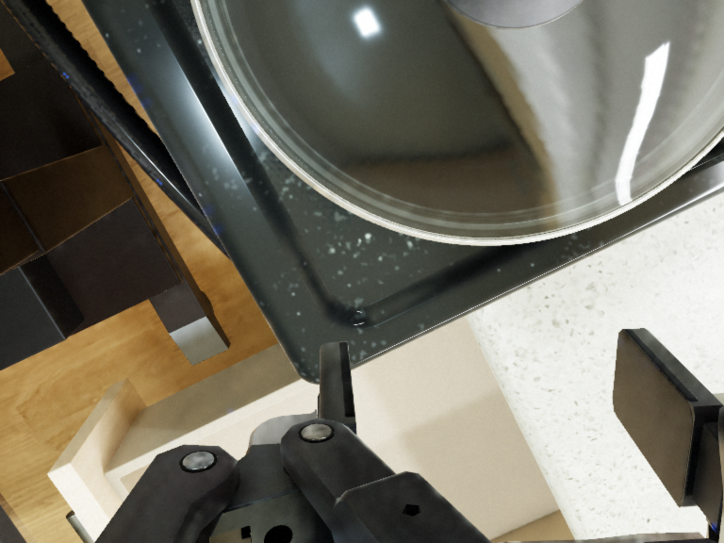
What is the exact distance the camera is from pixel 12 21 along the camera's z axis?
107.2 centimetres

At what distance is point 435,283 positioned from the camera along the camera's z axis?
356 millimetres

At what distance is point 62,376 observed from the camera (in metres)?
1.340

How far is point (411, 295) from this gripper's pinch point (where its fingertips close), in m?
0.188

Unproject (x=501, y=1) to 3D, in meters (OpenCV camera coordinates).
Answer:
(0.038, -0.074, 0.200)

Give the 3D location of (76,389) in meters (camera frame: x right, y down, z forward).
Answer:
(-0.528, 0.219, 1.348)

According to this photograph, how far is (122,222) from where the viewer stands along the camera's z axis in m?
1.142

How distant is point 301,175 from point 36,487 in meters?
1.392

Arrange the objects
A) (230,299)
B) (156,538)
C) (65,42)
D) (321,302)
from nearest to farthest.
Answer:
(156,538), (321,302), (65,42), (230,299)

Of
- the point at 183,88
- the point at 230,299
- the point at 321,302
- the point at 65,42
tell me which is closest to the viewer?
the point at 183,88

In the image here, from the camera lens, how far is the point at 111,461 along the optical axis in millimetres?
521

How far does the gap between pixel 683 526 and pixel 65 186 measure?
790 millimetres

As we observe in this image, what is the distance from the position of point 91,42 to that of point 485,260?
103.4 cm

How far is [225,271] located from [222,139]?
0.981 meters

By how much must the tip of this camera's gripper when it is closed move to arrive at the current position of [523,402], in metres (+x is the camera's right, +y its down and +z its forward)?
(0.068, 0.055, 0.260)

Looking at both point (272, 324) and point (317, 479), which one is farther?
point (272, 324)

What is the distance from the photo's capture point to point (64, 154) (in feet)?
3.645

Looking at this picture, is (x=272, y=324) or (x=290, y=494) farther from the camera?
(x=272, y=324)

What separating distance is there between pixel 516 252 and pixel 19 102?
97.5 cm

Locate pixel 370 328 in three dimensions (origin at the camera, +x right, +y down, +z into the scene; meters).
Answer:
(0.004, 0.028, 0.357)

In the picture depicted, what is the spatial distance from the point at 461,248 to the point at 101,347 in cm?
111.4

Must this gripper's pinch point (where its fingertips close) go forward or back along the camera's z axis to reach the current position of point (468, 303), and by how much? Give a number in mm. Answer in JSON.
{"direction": "forward", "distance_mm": 185}

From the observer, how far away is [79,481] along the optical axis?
0.481m

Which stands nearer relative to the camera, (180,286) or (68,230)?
(68,230)

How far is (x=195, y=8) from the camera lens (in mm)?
219

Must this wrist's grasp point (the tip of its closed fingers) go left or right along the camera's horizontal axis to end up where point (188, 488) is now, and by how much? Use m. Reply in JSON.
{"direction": "left", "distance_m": 0.053}

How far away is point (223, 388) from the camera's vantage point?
1.797 ft
